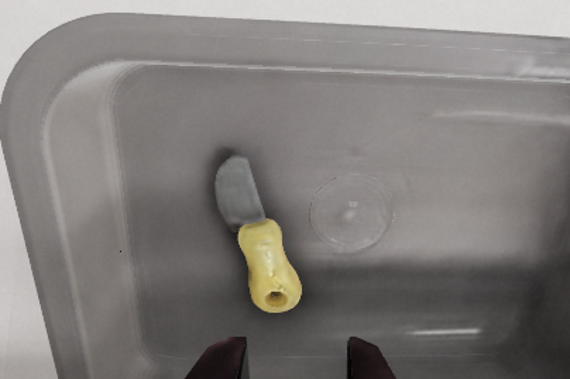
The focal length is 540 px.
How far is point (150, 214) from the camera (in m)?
0.222
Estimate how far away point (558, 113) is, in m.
0.216
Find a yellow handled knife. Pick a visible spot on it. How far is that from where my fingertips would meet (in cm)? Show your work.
Where the fingertips would meet: pixel (297, 367), depth ~ 16.2 cm
Yellow handled knife: pixel (278, 295), depth ~ 23.8 cm
Forward = object depth - fingertip depth = 23.8 - 16.2 = 7.6 cm
Right of the fingertips ~ -1.2 cm
Down from the fingertips ~ -1.3 cm
Total distance = sqrt(forward**2 + right**2 + down**2) = sqrt(7.6**2 + (-1.2)**2 + (-1.3)**2) = 7.8 cm
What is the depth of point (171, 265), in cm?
23.5
